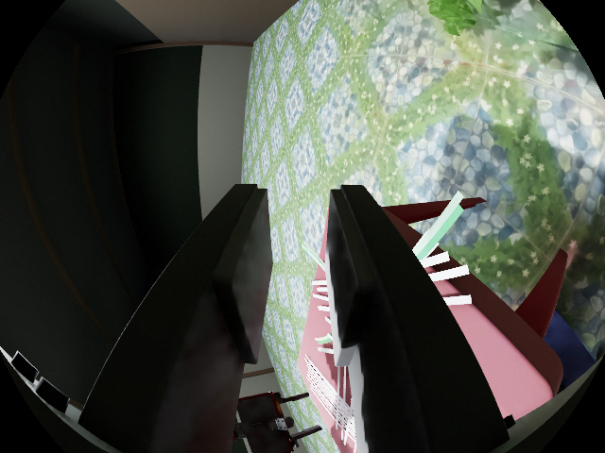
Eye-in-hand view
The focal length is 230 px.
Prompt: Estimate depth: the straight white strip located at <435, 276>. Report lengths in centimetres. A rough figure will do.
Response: 20 cm

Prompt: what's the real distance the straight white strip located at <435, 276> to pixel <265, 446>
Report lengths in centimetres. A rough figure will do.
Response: 45 cm

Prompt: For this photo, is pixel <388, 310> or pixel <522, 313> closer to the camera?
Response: Pixel <388, 310>

